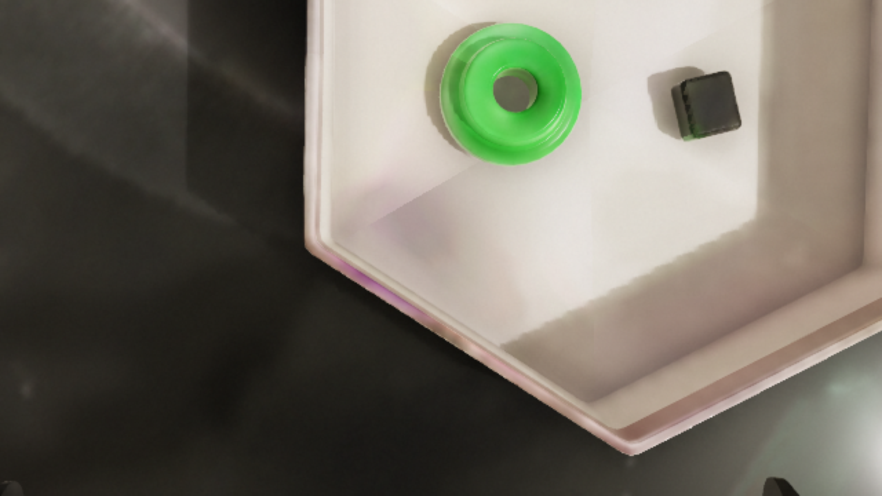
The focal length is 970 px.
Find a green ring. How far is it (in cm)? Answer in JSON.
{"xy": [467, 90], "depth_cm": 21.5}
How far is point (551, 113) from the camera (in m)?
0.216
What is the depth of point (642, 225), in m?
0.231
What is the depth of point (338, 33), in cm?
22.6
